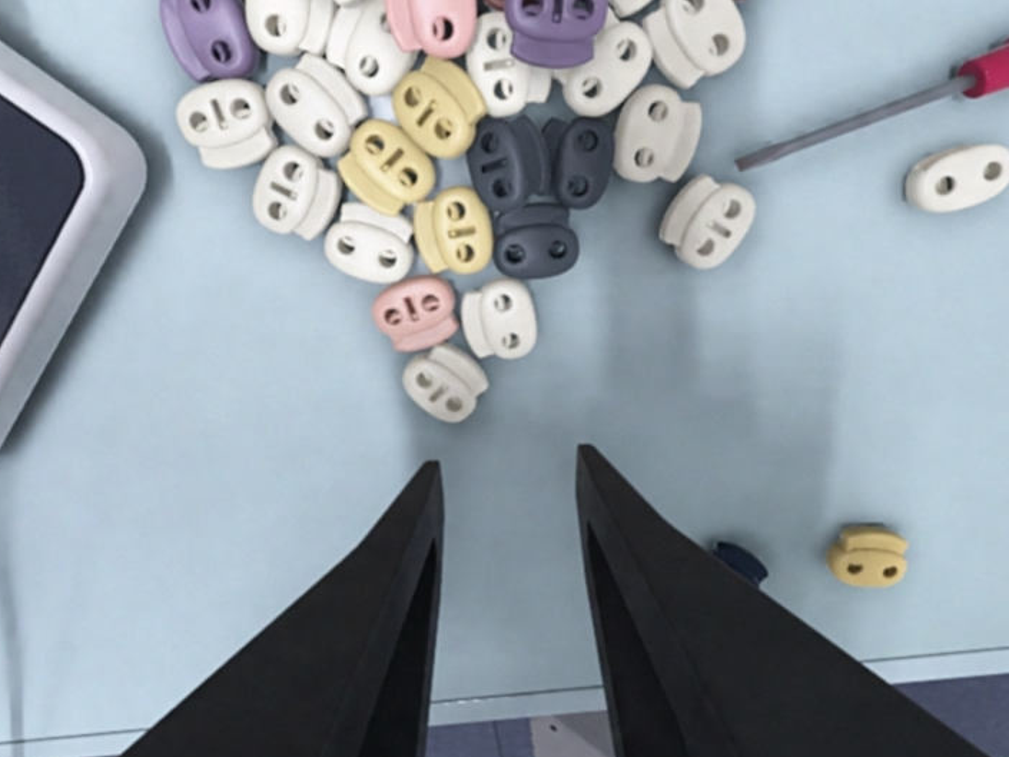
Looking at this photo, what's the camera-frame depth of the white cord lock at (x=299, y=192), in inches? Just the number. 4.6
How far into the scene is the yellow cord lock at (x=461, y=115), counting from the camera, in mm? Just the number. 109
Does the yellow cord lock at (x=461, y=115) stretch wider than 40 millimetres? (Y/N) N
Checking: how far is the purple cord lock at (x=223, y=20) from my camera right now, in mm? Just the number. 108
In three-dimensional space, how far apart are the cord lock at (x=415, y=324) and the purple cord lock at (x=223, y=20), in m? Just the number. 0.073
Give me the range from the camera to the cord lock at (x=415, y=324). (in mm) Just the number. 127
